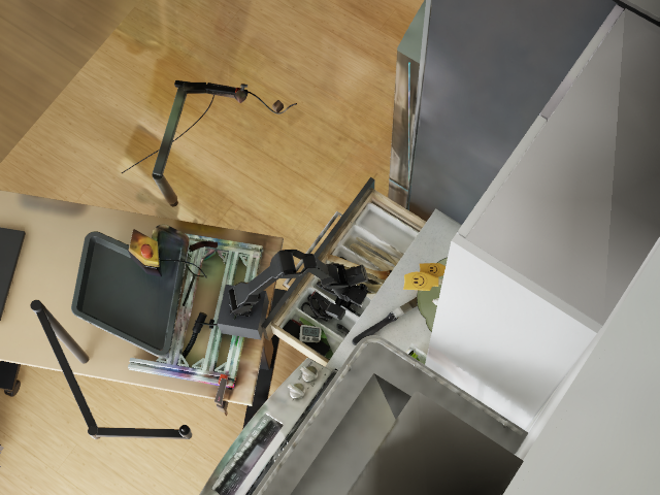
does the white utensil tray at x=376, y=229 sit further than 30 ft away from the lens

Nope

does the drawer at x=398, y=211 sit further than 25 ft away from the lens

Nope

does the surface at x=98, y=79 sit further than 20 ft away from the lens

Nope

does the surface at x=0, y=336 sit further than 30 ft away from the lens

Nope

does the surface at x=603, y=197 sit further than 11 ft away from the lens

Nope

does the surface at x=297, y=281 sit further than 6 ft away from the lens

Yep

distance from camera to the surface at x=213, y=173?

15.9 ft

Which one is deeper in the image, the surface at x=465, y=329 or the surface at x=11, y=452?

The surface at x=11, y=452

